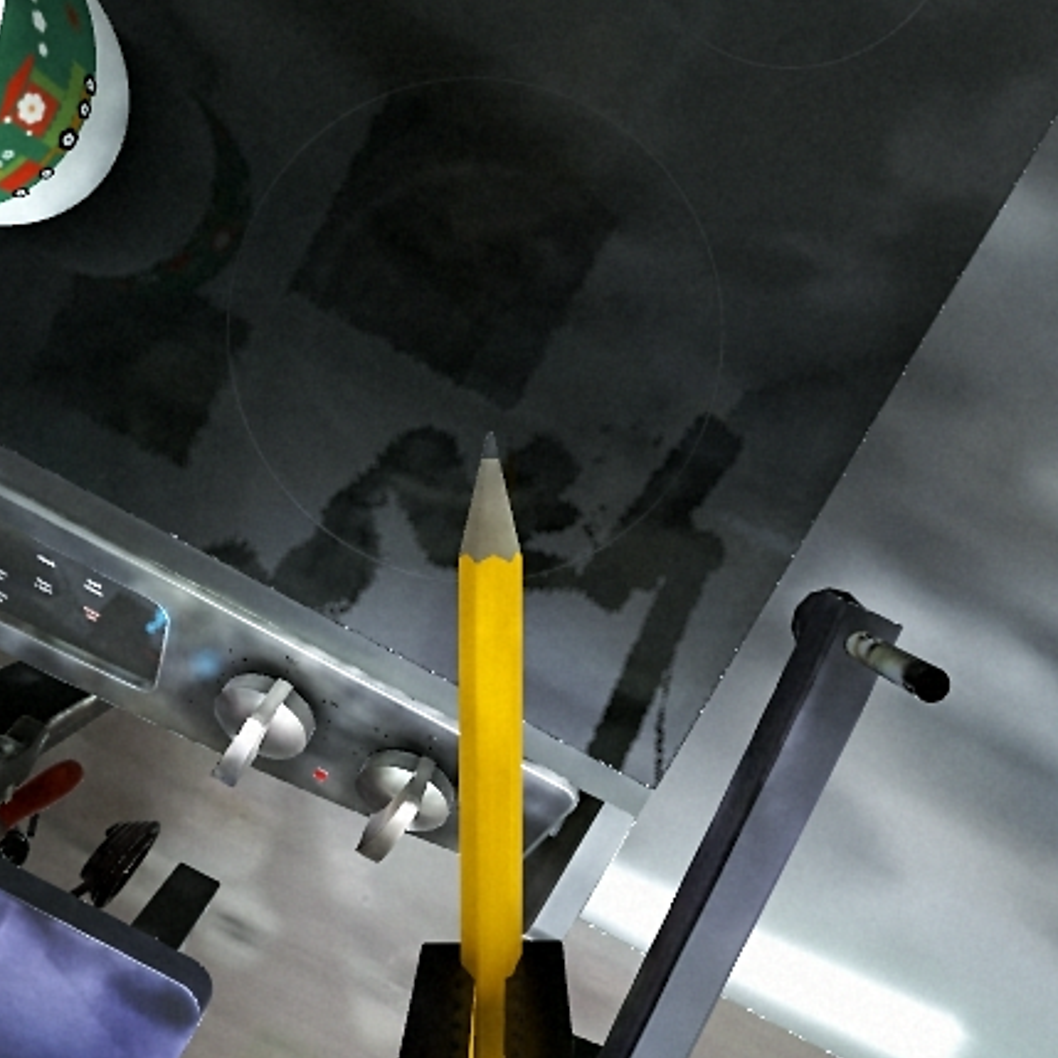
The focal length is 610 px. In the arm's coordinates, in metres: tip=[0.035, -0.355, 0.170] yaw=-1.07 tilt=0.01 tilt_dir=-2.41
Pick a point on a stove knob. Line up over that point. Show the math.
Stove knob: pixel (265, 709)
Going straight down, the gripper lands at: (508, 593)
Gap right in the picture ≈ -0.114 m
Gap up in the picture ≈ -0.052 m
Picture right, in the arm's axes = (cos(yaw), sin(yaw)) = (cos(-1.07), sin(-1.07)) = (0.480, -0.877)
Picture up, in the arm's axes = (-sin(yaw), cos(yaw)) = (0.877, 0.480)
Move = gap right × picture right + gap up × picture up = -0.114 × (0.480, -0.877) + (-0.052) × (0.877, 0.480) = (-0.100, 0.075) m
New position = tip + move = (0.035, -0.355) + (-0.100, 0.075) = (-0.065, -0.280) m
Distance to move = √((-0.100)² + 0.075²) = 0.125 m
Already lined up (within 0.02 m)? 0.125 ≥ 0.02, so no
